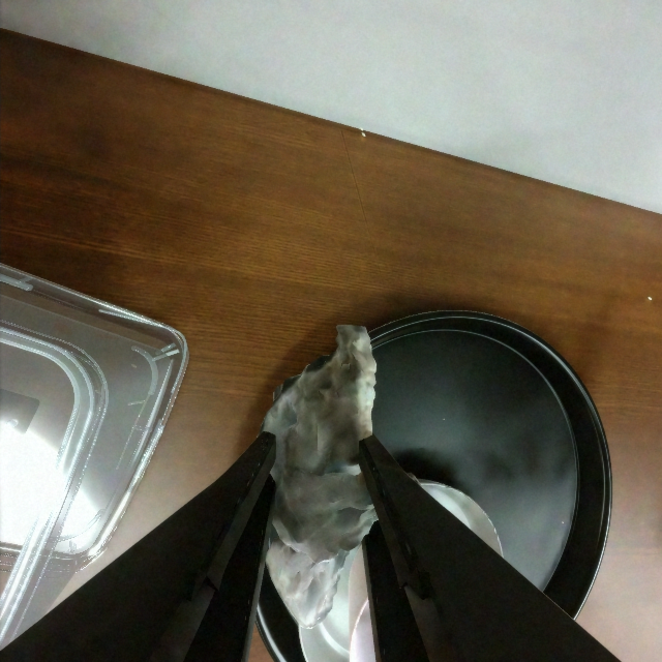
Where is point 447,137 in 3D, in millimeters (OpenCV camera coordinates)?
(106, -177, 212)

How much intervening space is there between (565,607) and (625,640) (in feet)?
0.495

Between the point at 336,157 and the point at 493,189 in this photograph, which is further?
the point at 493,189

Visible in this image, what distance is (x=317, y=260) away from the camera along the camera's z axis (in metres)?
0.205

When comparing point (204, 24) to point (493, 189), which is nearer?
point (204, 24)

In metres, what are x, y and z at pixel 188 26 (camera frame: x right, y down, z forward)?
(-0.093, -0.199, 0.151)

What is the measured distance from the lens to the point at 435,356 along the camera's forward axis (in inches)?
8.73

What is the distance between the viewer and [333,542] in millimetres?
68

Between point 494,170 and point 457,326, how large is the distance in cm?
17.1

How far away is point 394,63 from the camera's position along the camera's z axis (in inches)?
6.30

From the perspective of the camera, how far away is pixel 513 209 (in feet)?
0.802

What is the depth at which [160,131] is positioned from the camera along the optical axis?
0.182 meters

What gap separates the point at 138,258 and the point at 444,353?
273 millimetres

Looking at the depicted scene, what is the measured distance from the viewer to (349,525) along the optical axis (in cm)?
6.6

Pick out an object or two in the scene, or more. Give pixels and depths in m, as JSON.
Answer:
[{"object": "crumpled tissue", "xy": [312, 460], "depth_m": 0.073}]

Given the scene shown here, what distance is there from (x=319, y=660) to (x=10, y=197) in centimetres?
41.9

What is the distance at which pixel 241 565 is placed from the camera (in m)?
0.063

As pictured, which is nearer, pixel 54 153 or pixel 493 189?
pixel 54 153
